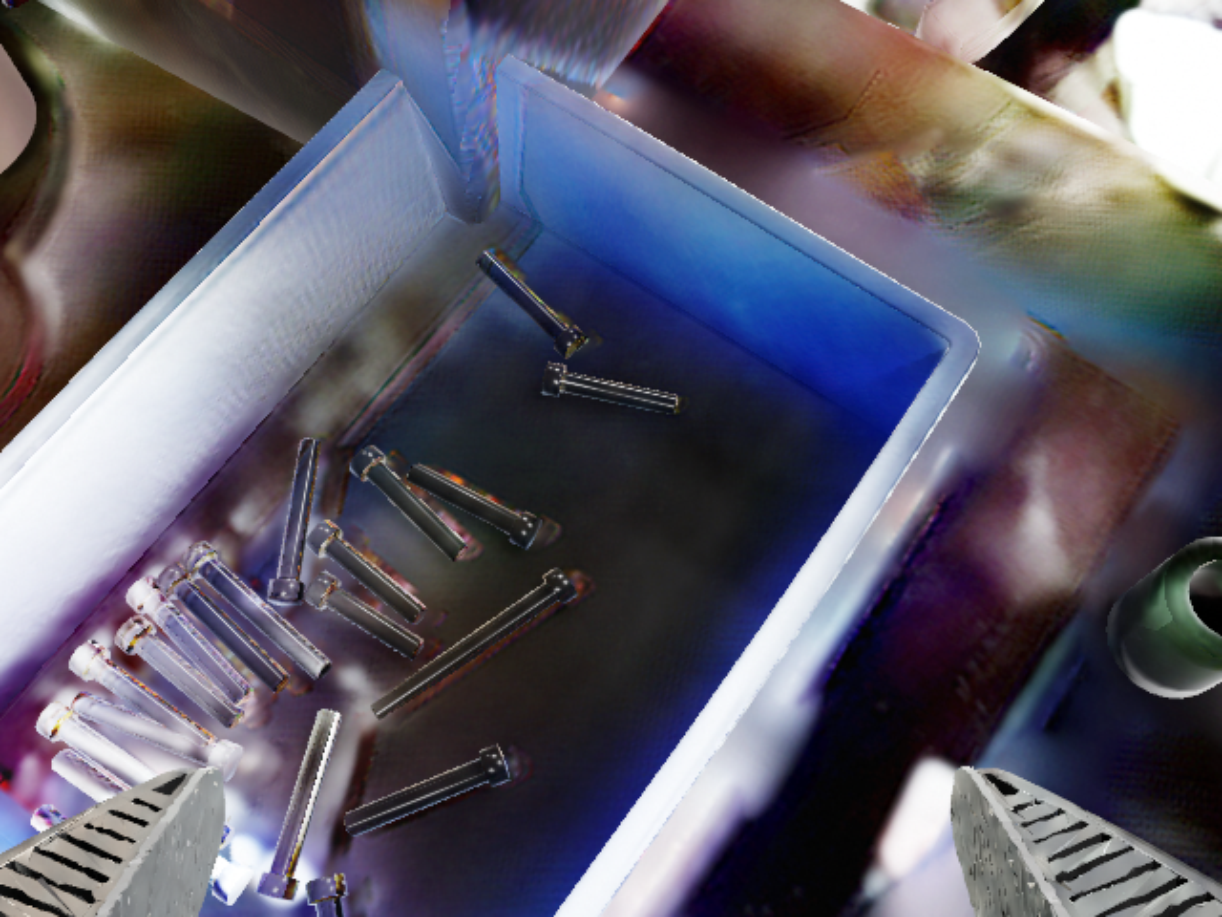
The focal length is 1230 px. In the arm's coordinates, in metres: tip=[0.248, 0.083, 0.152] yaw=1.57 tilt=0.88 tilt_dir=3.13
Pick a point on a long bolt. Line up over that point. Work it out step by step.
Long bolt: pixel (302, 482)
Where the gripper would land: (593, 850)
Offset right in the picture ≈ -0.094 m
Offset up in the picture ≈ 0.113 m
Picture right, in the arm's axes = (cos(yaw), sin(yaw)) = (cos(1.57), sin(1.57)) = (0.001, 1.000)
Picture up, in the arm's axes = (-sin(yaw), cos(yaw)) = (-1.000, 0.001)
Move = offset right * picture right + offset up * picture up = -0.094 * (0.001, 1.000) + 0.113 * (-1.000, 0.001) = (-0.113, -0.094) m
New position = tip + move = (0.248, 0.083) + (-0.113, -0.094) = (0.135, -0.011) m
Distance to move = sqrt((-0.113)^2 + (-0.094)^2) = 0.147 m
Lined up already (within 0.02 m)? 0.147 >= 0.02, so no
